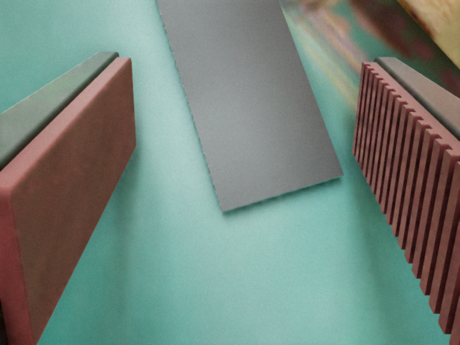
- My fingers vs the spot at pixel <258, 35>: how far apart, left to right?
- 3 mm to the right
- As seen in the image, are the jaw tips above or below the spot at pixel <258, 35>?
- below
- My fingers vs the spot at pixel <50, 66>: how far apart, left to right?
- 51 mm to the left
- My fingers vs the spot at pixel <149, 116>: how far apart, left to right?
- 25 mm to the left
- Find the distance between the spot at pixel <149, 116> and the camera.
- 142 mm
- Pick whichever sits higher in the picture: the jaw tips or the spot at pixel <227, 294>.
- the jaw tips
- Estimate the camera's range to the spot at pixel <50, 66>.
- 145 mm
